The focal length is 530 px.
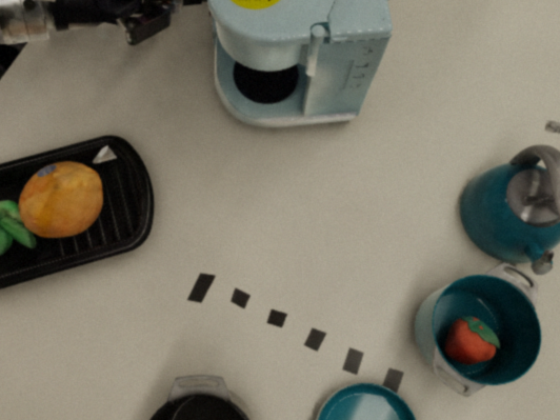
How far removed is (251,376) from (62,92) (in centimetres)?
44.8

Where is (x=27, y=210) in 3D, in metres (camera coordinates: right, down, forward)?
(-0.281, 0.000, 0.580)

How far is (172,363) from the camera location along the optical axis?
61.3cm

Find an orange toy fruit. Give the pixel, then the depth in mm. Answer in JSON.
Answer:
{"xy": [65, 187], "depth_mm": 578}

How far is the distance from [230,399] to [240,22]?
36.7cm

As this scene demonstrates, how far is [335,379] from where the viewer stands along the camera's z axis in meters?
0.617

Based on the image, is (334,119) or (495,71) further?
(495,71)

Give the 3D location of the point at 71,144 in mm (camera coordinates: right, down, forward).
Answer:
(-263, -82, 657)

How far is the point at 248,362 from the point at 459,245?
11.65 inches

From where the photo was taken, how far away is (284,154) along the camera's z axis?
0.694 metres

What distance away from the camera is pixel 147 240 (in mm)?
653

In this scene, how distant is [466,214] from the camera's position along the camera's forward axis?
0.661 meters

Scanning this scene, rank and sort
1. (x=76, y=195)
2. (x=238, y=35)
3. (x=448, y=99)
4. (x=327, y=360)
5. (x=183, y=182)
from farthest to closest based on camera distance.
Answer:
(x=448, y=99)
(x=183, y=182)
(x=327, y=360)
(x=76, y=195)
(x=238, y=35)

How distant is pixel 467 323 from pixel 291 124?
0.318m

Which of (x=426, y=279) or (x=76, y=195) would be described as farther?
(x=426, y=279)

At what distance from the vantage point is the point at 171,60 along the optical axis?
0.727m

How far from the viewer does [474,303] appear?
2.122ft

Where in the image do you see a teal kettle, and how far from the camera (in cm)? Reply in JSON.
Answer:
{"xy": [494, 234], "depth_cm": 63.0}

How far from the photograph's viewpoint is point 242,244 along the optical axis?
65.7 centimetres

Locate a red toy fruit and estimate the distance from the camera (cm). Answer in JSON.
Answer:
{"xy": [474, 337], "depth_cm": 58.5}

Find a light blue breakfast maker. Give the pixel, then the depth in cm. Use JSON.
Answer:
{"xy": [317, 12], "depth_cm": 51.2}
